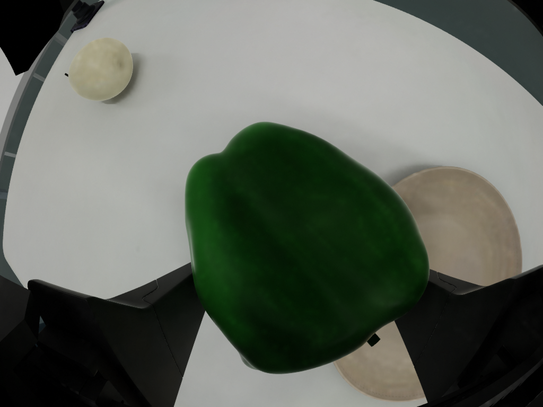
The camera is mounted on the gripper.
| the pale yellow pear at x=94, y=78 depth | 16.3 cm. |
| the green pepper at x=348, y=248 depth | 5.8 cm. |
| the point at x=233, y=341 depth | 6.1 cm. |
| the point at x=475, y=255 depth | 16.3 cm. |
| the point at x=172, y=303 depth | 6.5 cm. |
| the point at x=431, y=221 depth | 17.1 cm. |
